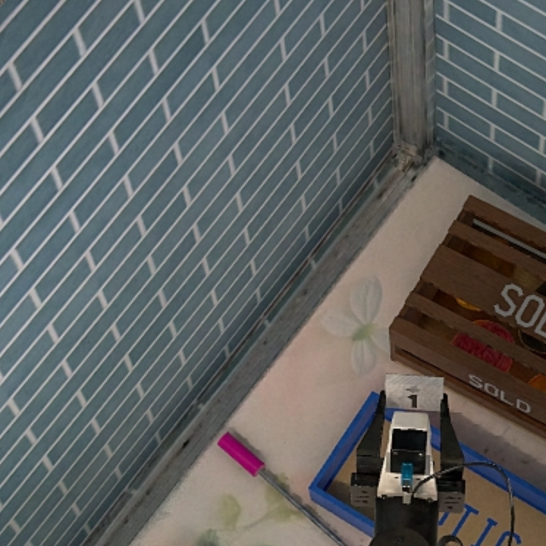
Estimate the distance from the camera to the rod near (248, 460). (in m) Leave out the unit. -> 2.02
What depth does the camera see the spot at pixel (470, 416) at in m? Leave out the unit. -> 2.04
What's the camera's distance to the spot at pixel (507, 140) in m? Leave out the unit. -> 2.09
